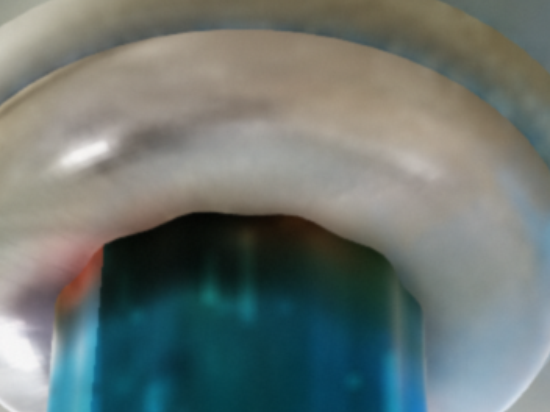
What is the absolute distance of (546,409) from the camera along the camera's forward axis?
0.156 meters

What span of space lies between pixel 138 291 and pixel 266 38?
2.3 cm

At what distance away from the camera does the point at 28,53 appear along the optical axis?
112mm

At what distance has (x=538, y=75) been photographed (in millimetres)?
117

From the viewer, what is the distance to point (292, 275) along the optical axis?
0.111m

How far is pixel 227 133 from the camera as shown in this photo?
10.9 cm

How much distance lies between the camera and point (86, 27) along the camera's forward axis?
11.0 centimetres

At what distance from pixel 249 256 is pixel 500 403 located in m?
0.036

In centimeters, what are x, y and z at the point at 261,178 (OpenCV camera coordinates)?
(-0.1, -0.2, 11.2)

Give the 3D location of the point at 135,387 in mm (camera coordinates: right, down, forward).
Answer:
(-11, 14, 106)

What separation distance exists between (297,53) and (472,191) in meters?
0.019

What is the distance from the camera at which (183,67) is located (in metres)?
0.109

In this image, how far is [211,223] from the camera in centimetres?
11.4

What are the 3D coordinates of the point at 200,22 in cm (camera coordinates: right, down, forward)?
(-0.6, -1.5, 11.0)

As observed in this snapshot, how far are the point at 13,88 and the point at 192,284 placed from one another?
0.023 meters

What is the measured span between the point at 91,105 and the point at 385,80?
0.024 meters

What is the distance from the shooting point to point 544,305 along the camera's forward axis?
12.5 cm
